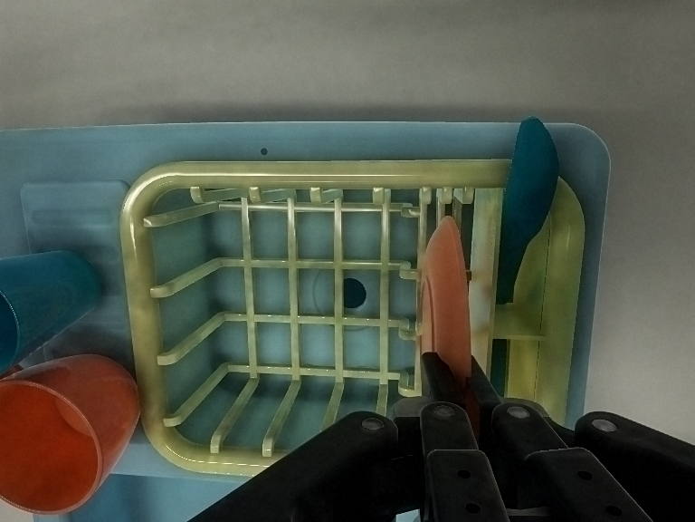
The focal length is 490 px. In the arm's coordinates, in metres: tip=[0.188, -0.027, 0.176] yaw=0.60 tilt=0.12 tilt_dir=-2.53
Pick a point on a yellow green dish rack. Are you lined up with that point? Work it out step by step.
Yellow green dish rack: pixel (534, 368)
Spot straight below the gripper: (432, 295)
Error right in the picture ≈ 0.039 m
Error up in the picture ≈ -0.015 m
Picture right, in the arm's axes = (cos(yaw), sin(yaw)) = (cos(0.60), sin(0.60)) = (0.825, 0.565)
Picture up, in the arm's axes = (-sin(yaw), cos(yaw)) = (-0.565, 0.825)
Move = error right * picture right + error up * picture up = 0.039 * (0.825, 0.565) + (-0.015) * (-0.565, 0.825) = (0.041, 0.010) m
New position = tip + move = (0.188, -0.027) + (0.041, 0.010) = (0.229, -0.017) m
Length of the move = sqrt(0.041^2 + 0.010^2) = 0.042 m
Lined up (within 0.02 m)? 0.042 >= 0.02, so no
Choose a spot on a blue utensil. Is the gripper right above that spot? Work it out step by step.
Blue utensil: pixel (530, 169)
Spot straight below the gripper: (432, 295)
Error right in the picture ≈ 0.027 m
Error up in the picture ≈ 0.068 m
Picture right, in the arm's axes = (cos(yaw), sin(yaw)) = (cos(0.60), sin(0.60)) = (0.825, 0.565)
Picture up, in the arm's axes = (-sin(yaw), cos(yaw)) = (-0.565, 0.825)
Move = error right * picture right + error up * picture up = 0.027 * (0.825, 0.565) + 0.068 * (-0.565, 0.825) = (-0.016, 0.071) m
New position = tip + move = (0.188, -0.027) + (-0.016, 0.071) = (0.172, 0.044) m
Length of the move = sqrt((-0.016)^2 + 0.071^2) = 0.073 m
Lined up (within 0.02 m)? 0.073 >= 0.02, so no
